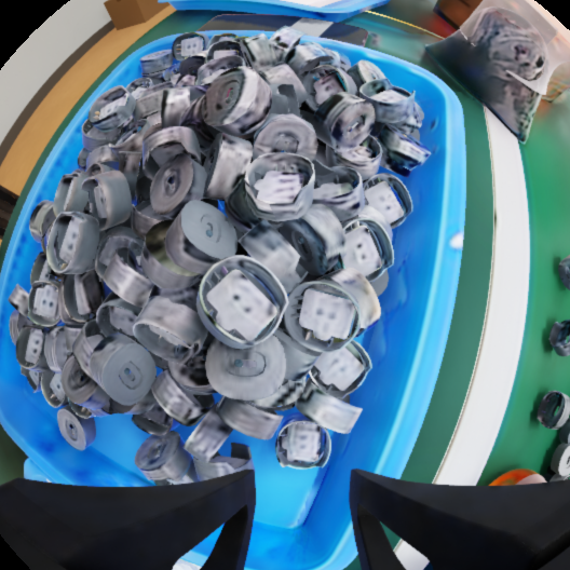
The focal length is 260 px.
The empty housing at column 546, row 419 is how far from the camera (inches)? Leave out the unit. 4.1
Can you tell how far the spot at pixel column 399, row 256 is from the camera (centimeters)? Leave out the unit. 12.4
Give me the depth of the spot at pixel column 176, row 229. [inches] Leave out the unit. 3.3
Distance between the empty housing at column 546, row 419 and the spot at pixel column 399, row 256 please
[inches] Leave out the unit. 6.9
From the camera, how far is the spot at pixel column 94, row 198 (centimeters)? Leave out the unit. 9.9
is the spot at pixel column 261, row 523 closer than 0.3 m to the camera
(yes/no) yes
